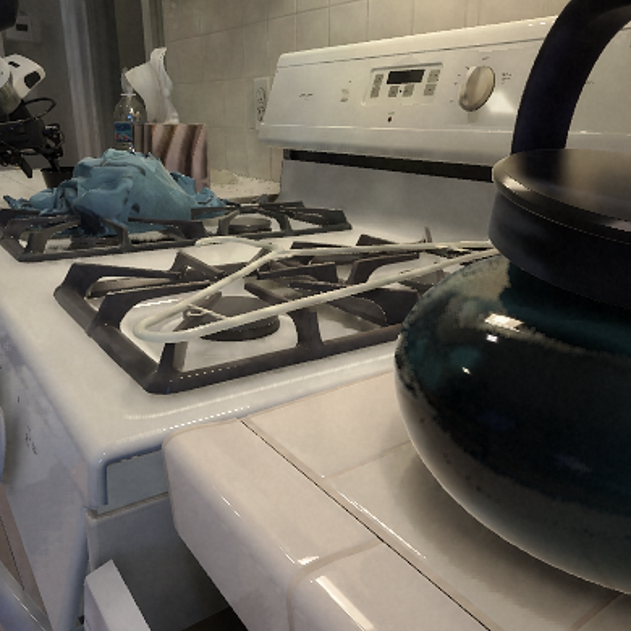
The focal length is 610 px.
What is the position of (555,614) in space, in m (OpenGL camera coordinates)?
(0.077, -0.095, -0.194)

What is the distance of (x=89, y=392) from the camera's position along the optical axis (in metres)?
0.347

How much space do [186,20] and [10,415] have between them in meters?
1.413

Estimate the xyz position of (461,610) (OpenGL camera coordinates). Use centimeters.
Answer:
(4.7, -9.5, -19.6)

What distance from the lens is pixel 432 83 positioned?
786 mm

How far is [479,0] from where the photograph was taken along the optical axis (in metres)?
0.833

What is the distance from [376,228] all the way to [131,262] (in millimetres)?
388

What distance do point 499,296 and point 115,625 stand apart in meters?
0.210

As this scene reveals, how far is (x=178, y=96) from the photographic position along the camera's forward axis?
1.703 metres

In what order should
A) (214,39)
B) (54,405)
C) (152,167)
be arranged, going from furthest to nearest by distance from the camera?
(214,39) > (152,167) > (54,405)

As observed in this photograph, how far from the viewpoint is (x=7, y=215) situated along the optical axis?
84.6cm

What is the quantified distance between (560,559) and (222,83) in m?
1.473

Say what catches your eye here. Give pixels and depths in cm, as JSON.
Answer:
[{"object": "white plastic clothes hanger", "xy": [224, 322], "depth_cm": 36.9}, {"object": "stove grate", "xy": [395, 304], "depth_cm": 47.2}, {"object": "kettle", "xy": [597, 235], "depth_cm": 19.4}]

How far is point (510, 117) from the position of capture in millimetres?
677

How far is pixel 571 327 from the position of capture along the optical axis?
0.659 ft

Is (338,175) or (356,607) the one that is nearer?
(356,607)

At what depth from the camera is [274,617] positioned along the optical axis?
22.3cm

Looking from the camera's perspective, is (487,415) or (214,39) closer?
(487,415)
